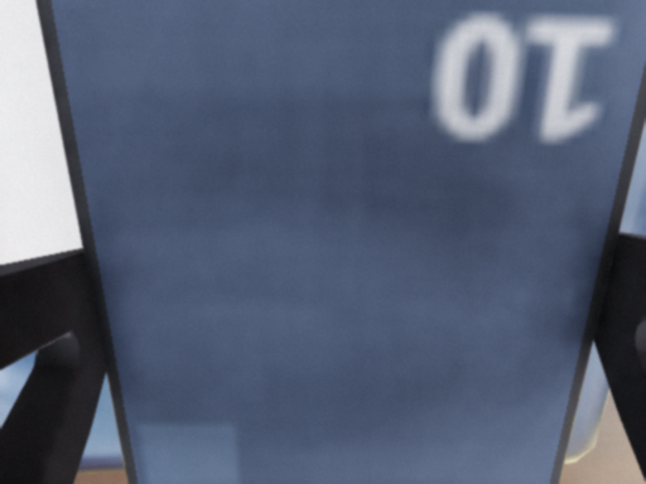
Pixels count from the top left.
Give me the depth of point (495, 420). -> 3.8 inches
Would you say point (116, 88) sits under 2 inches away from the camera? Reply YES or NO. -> NO
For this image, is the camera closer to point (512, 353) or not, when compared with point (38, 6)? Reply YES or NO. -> NO
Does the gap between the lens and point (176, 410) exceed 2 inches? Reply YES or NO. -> YES
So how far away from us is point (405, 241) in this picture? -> 3.3 inches
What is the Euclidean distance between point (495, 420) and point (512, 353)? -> 0.5 inches
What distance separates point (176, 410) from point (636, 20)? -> 3.2 inches
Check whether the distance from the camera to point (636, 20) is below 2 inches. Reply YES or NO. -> NO
